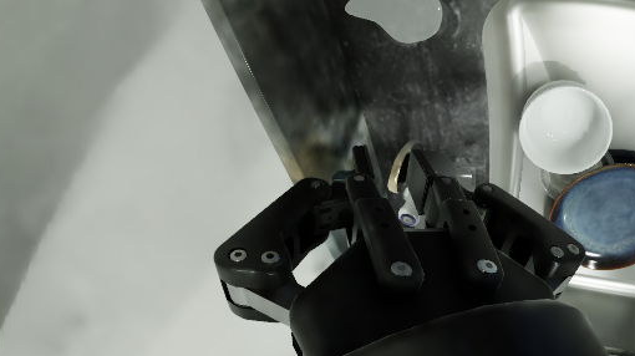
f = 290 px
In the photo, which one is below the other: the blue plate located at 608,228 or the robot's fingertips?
the blue plate located at 608,228

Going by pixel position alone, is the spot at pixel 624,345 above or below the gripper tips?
below

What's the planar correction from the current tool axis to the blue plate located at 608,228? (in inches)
right: 16 in / down: 5 in

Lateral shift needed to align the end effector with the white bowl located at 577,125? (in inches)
right: 11 in

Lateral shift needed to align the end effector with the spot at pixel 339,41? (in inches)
left: 1 in

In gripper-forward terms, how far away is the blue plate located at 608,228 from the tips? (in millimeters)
approximately 93 mm

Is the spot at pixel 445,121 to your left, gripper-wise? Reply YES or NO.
NO

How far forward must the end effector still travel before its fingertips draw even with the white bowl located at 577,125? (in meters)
approximately 0.12 m

